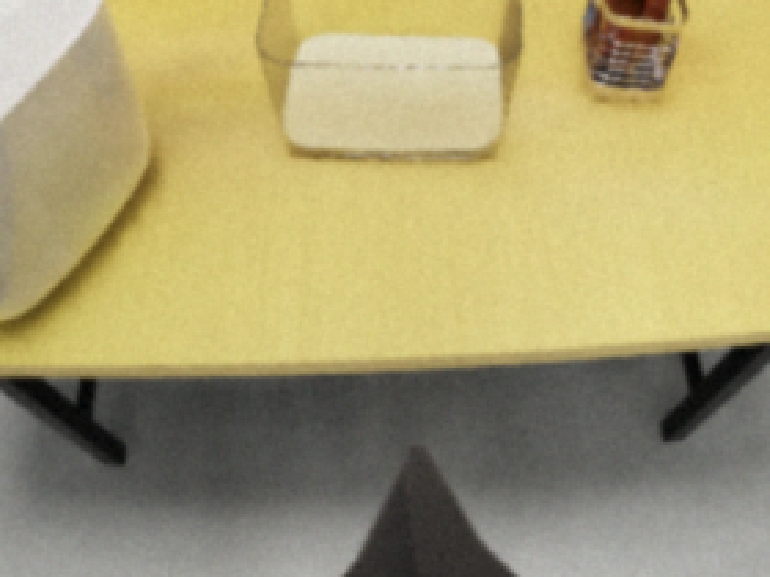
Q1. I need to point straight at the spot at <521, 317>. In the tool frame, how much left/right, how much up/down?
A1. right by 3.2 inches and down by 7.3 inches

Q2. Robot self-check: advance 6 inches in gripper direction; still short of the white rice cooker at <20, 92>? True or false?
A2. true

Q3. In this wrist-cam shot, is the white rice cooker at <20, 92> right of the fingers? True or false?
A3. false

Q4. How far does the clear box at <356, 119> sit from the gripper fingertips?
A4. 17.6 inches

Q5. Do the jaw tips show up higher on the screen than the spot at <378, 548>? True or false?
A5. true

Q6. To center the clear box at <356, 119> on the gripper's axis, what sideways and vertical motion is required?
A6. left by 1.6 inches and down by 2.4 inches

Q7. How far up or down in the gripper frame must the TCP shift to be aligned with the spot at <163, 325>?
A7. down by 7.4 inches

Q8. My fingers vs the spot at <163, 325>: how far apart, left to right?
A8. left by 7.4 inches

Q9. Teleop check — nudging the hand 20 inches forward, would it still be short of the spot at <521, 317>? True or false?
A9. false

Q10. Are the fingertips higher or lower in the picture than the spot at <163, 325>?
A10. lower

